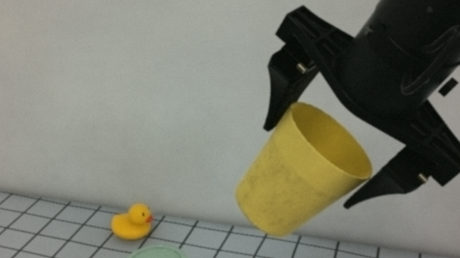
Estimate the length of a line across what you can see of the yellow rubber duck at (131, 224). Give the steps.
Real size ≈ 5.2 cm
Endpoints: (114, 234), (150, 214)
Size in the image = √((150 − 114)² + (234 − 214)²) = 41 px
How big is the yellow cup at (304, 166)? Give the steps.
Real size ≈ 10.4 cm
Endpoints: (250, 221), (344, 127)
Size in the image = √((344 − 250)² + (221 − 127)²) = 133 px
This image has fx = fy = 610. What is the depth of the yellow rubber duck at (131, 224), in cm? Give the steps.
Depth = focal length × real size / size in the image = 610 × 5.2 / 41 = 77.4 cm
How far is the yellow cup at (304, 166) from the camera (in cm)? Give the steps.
Depth = focal length × real size / size in the image = 610 × 10.4 / 133 = 47.7 cm
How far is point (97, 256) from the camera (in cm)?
75.2
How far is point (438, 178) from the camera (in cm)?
37.5
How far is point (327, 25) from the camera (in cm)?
40.5
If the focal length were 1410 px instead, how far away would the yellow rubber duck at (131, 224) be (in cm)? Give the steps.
Depth = focal length × real size / size in the image = 1410 × 5.2 / 41 = 178.8 cm
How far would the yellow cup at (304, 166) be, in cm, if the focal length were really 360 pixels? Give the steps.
Depth = focal length × real size / size in the image = 360 × 10.4 / 133 = 28.2 cm
